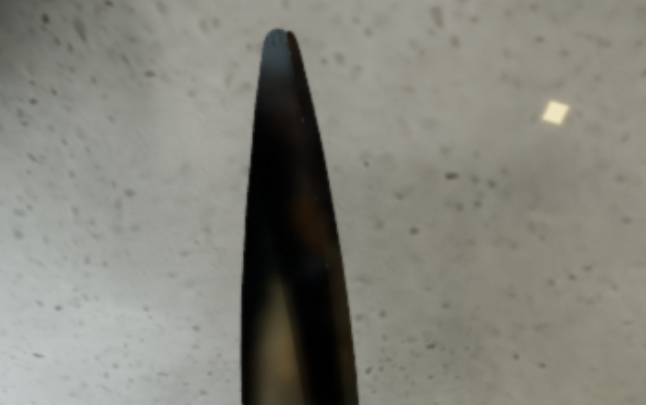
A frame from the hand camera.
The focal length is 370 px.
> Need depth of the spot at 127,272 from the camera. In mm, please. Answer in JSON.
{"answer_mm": 129}
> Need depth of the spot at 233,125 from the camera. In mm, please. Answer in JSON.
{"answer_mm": 113}
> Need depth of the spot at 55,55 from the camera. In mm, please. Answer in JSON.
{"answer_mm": 104}
